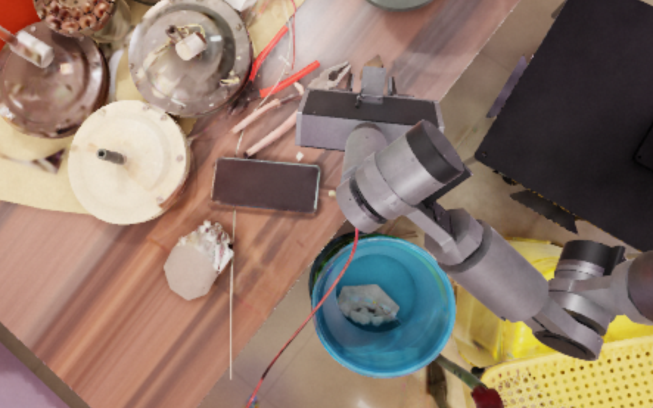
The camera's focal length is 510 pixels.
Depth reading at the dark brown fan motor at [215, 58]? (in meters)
0.720
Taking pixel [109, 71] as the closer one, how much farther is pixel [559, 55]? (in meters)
0.430
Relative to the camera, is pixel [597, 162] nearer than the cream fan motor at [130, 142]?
No.
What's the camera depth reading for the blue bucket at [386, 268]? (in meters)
1.213
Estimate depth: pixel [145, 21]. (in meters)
0.743
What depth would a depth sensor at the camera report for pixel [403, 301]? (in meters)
1.210
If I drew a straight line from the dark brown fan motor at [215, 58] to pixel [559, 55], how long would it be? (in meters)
0.854
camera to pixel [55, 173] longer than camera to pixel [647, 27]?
No.
